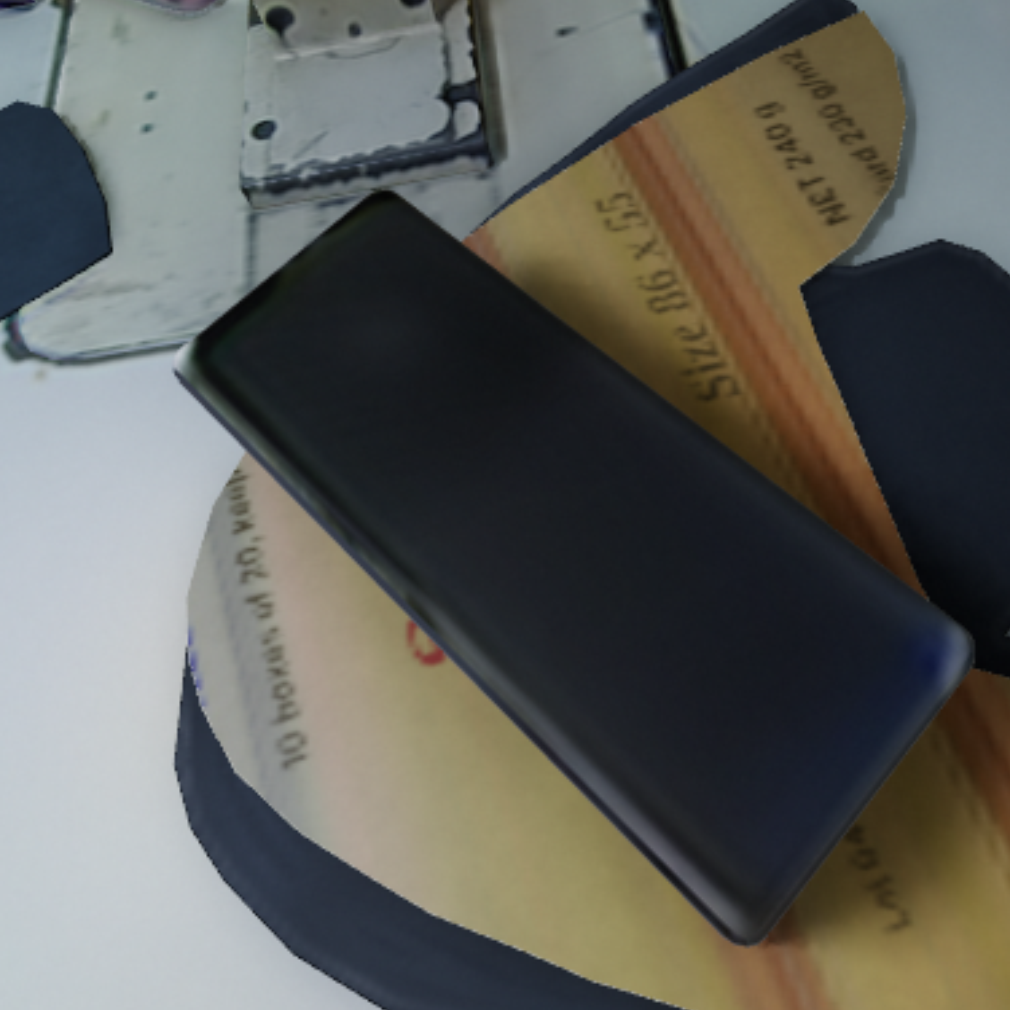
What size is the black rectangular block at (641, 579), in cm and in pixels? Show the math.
Real size ≈ 12.5 cm
Edge pixels: (306, 244), (867, 805)
Size in pixels = √((867 − 306)² + (805 − 244)²) = 793 px
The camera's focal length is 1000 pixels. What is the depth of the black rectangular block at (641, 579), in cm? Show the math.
Depth = focal length × real size ÷ size in pixels = 1000 × 12.5 ÷ 793 = 15.8 cm
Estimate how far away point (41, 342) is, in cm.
24.7
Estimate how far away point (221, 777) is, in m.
0.188
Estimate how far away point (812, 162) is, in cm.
23.6
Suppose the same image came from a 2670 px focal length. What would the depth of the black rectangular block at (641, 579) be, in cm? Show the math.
Depth = focal length × real size ÷ size in pixels = 2670 × 12.5 ÷ 793 = 42.1 cm
